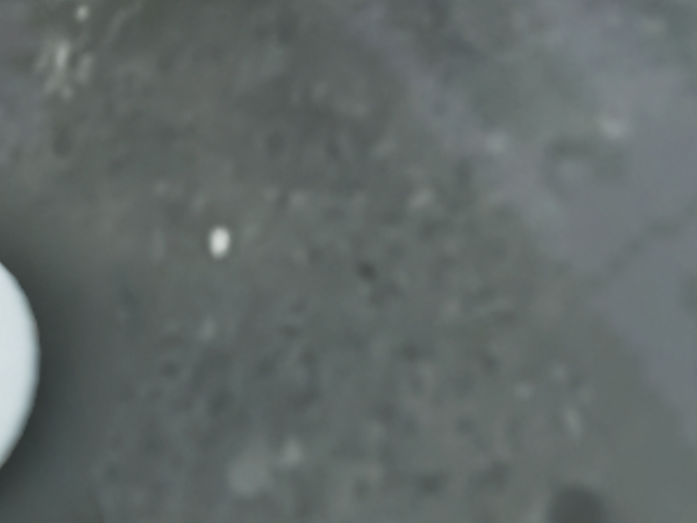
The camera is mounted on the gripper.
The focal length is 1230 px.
Question: How far do you reckon point <22, 431> is from point <8, 301> (mm)?
Answer: 23

Question: In this picture, how far from the camera is point <8, 301> (mm)?
Answer: 216

Question: What distance is point <5, 312> from the camera at (mm)?
Answer: 213

Question: Find the distance between point <10, 407> and the camera. Report lengths in mm.
Answer: 212

Question: Give the 3D distance separating point <10, 407> and point <5, 312>. Report lengths in mm.
Answer: 16

Question: So how far away from us is point <22, 431> in this picture (mm)?
Answer: 217

